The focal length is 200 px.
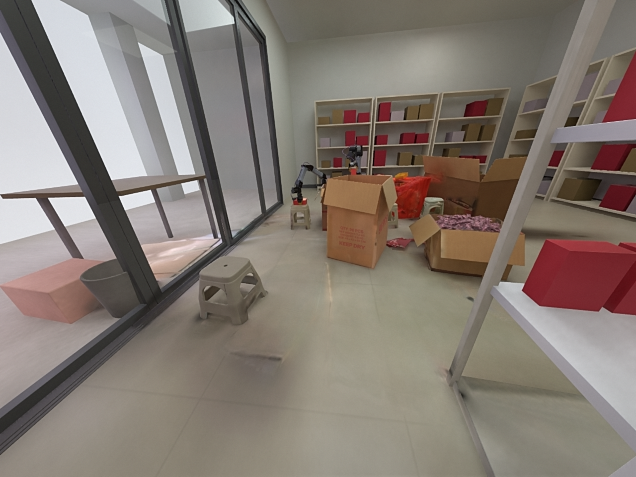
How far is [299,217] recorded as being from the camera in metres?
2.706

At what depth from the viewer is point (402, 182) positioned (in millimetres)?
2828

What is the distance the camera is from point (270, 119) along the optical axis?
3.221m

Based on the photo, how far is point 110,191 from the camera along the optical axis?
102.8cm

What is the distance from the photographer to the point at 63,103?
85.2 cm

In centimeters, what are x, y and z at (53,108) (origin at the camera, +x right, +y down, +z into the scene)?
(-111.2, -54.9, 82.2)

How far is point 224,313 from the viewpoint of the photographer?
1122 millimetres

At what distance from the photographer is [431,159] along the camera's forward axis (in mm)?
2666

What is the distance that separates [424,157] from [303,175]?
178.0cm

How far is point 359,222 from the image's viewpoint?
1.526 metres

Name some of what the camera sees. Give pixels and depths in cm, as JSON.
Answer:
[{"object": "plastic stool", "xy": [227, 272], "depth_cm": 111.1}, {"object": "low stool", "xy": [303, 209], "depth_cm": 241.8}]

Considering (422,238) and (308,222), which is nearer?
(422,238)

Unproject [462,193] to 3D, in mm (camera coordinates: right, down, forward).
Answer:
(1722, -536, 2329)

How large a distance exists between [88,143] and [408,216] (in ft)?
9.835

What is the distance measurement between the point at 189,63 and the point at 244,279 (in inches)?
67.86

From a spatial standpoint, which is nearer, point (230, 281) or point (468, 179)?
point (230, 281)

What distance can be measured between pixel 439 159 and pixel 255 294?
2711 mm
